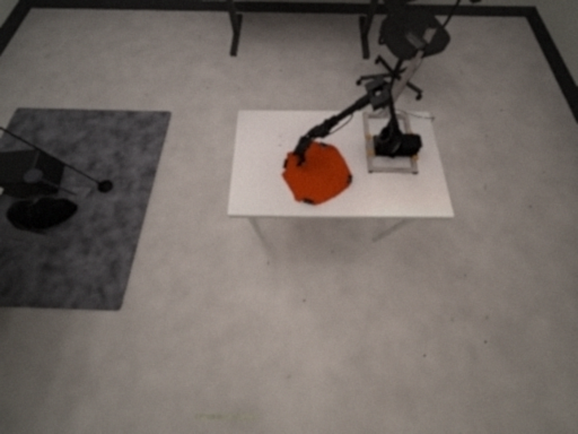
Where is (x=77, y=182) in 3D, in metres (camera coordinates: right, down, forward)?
(-1.779, -0.289, 1.809)

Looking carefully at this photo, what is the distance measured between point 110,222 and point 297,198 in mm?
1628

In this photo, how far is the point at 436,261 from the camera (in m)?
1.600

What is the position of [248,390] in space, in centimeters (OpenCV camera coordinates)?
(-25.1, 108.6, 135.0)

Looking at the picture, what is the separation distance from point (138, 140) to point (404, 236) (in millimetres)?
2420

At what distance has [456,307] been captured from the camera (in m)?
1.499

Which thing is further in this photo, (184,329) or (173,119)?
(173,119)

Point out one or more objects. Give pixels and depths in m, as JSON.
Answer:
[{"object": "orange cloth", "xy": [332, 179], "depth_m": 0.995}, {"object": "stand pole", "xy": [105, 188], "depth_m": 1.771}, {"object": "dark bag", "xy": [35, 216], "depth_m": 1.539}]

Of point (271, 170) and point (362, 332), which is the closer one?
point (271, 170)

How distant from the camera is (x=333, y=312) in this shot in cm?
149.1

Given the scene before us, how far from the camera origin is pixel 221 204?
1.751 metres

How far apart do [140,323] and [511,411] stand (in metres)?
2.423

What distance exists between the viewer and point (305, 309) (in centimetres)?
149.9

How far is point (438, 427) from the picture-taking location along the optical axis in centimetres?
128.8

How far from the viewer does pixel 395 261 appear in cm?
160.1

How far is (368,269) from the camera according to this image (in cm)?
158.3

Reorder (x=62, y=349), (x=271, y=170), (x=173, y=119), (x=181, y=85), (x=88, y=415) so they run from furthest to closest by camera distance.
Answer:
1. (x=181, y=85)
2. (x=173, y=119)
3. (x=62, y=349)
4. (x=88, y=415)
5. (x=271, y=170)

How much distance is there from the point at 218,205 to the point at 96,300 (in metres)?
1.062
